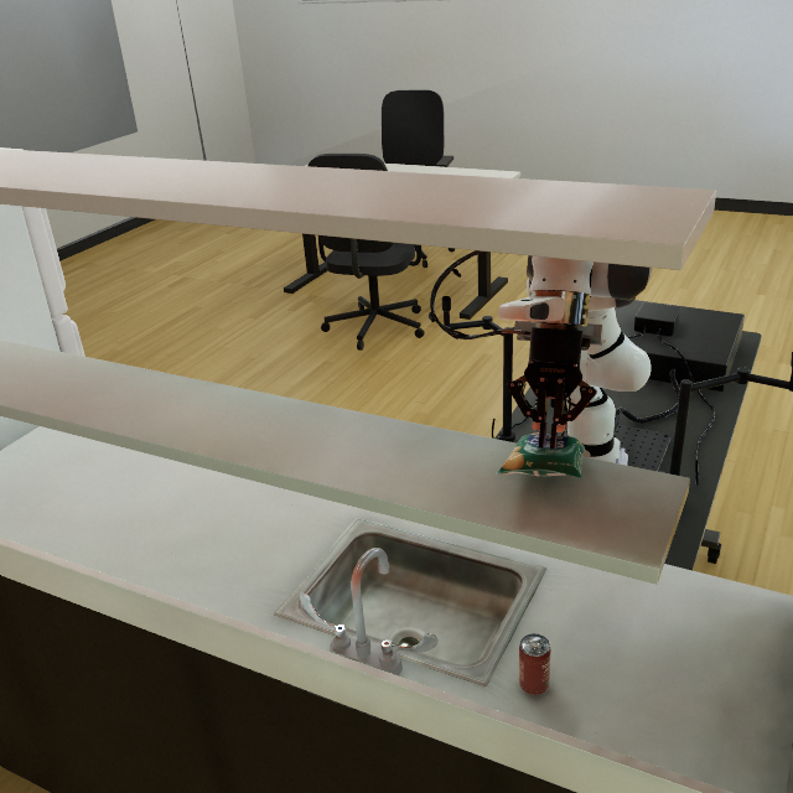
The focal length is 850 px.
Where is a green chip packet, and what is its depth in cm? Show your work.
Pixel: (568, 457)
Opposite edges: (511, 453), (582, 456)
Span in pixels = sqrt((582 - 511)**2 + (456 - 453)**2) = 71 px
True span ~ 10.2 cm
Distance from the camera = focal length * true span / span in pixels = 850 * 10.2 / 71 = 122.1 cm
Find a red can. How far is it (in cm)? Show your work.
Pixel: (534, 658)
Opposite edges: (535, 634), (535, 695)
Span in pixels = 695 - 634 = 61 px
True span ~ 11.1 cm
Distance from the camera = focal length * true span / span in pixels = 850 * 11.1 / 61 = 154.7 cm
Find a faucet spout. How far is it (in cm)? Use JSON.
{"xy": [366, 556], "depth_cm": 157.0}
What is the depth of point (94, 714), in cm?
208.0
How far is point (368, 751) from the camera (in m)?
1.609
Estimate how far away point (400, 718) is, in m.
1.517
